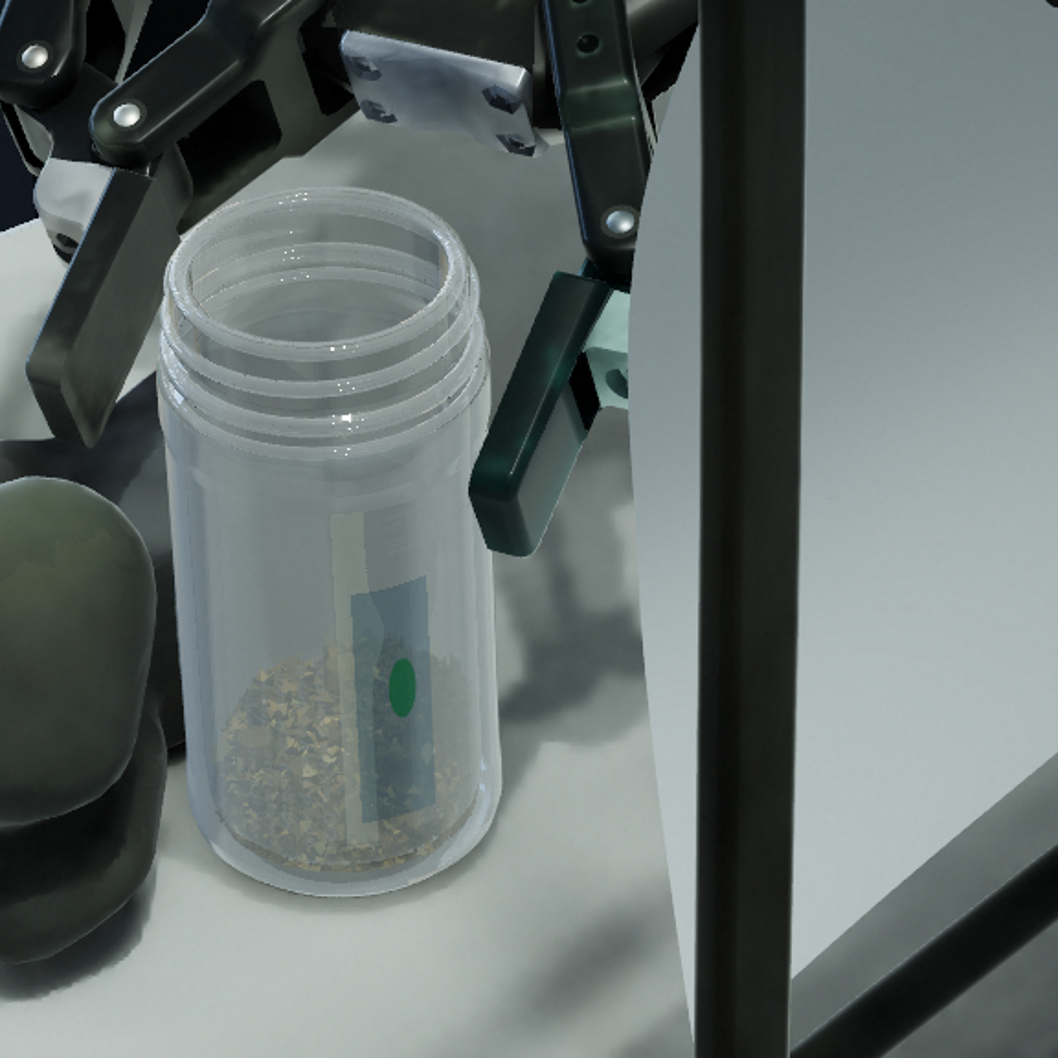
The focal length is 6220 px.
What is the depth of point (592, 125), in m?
0.910
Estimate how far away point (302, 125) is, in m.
0.950
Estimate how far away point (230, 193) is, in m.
0.949
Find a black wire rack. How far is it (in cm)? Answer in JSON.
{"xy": [733, 107], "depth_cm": 70.5}
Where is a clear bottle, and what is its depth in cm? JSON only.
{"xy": [362, 465], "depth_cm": 87.5}
